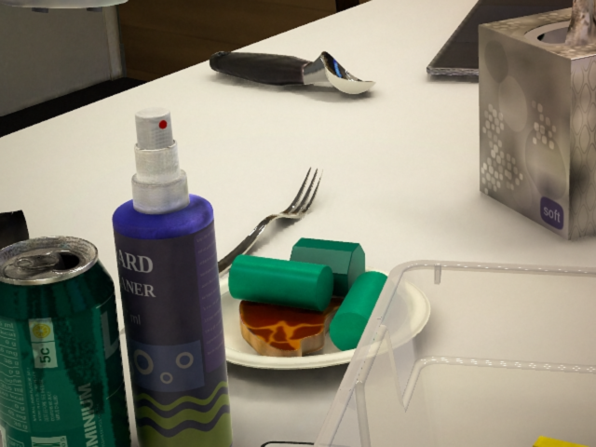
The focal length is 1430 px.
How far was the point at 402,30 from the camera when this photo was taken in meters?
1.55

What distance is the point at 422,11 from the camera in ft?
5.33

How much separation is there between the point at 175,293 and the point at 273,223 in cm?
35.9

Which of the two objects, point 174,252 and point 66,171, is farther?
point 66,171

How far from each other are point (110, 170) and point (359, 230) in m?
0.25

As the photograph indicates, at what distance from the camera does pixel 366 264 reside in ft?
3.20

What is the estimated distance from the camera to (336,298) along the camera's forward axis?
0.90 m

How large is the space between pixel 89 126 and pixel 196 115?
9.7 cm

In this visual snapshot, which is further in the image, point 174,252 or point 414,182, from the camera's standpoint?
point 414,182

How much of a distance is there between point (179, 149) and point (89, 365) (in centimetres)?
54.1

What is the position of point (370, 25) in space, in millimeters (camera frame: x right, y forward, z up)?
(80, 1578, 219)

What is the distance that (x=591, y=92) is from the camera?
95.8 centimetres

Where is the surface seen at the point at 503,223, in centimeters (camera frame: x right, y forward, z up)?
(14.8, 103.0, 0.0)

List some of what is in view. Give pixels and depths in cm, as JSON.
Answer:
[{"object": "green cylinder", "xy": [284, 286], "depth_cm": 87.1}, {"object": "black handled utensil", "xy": [276, 71], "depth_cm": 136.2}, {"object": "silver fork", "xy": [255, 236], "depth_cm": 101.0}, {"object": "purple spray bottle", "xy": [180, 282], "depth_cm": 69.8}]

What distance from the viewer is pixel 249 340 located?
85.9 cm

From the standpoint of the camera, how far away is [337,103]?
1.32m

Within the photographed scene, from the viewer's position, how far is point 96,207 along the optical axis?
3.623 feet

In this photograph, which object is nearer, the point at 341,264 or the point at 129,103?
the point at 341,264
